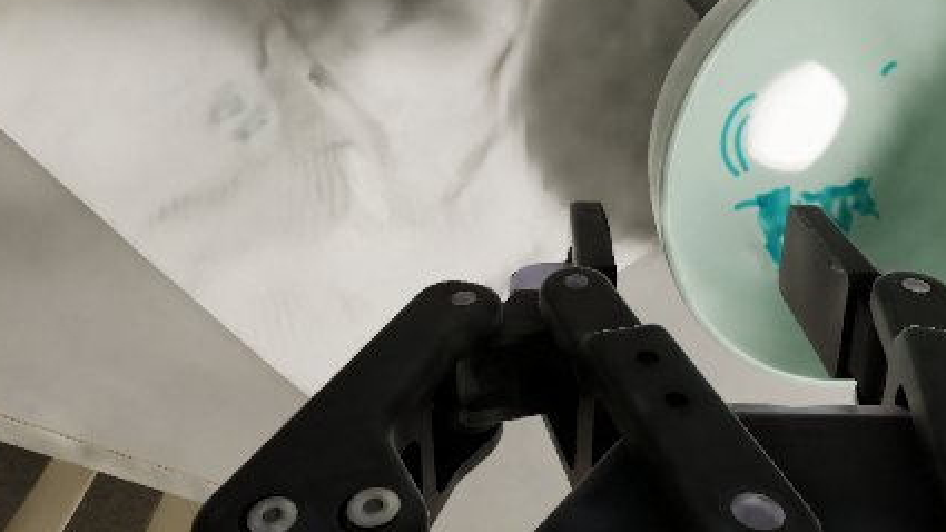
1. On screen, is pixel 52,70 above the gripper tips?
Yes.
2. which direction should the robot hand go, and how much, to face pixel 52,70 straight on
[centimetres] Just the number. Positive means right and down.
[-19.3, -2.0]
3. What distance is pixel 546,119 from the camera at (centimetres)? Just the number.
26.7
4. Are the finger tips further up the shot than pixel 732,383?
Yes.
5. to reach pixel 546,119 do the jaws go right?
No.
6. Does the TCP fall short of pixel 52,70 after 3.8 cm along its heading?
Yes.
